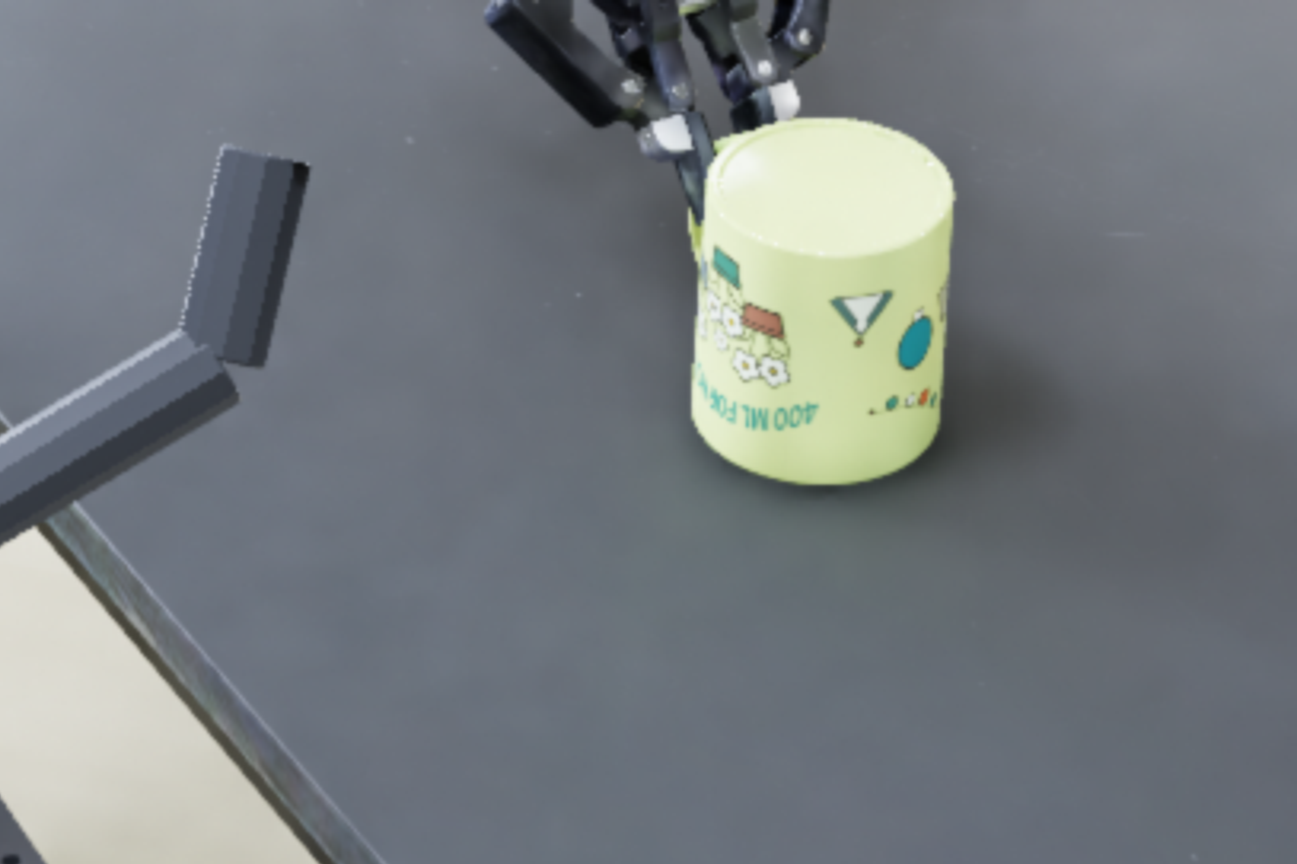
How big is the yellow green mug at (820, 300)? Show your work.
Actual span ≈ 12.5 cm
Edge pixels: (820, 118), (820, 483)
Span in the image = 483 - 118 = 365 px
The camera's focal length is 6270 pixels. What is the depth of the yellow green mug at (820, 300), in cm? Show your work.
Depth = focal length · actual span / span in the image = 6270 · 12.5 / 365 = 214.7 cm
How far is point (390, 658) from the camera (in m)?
2.075
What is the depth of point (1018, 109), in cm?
234.0
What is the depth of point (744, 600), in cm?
209.8
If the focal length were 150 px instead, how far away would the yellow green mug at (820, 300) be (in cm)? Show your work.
Depth = focal length · actual span / span in the image = 150 · 12.5 / 365 = 5.1 cm
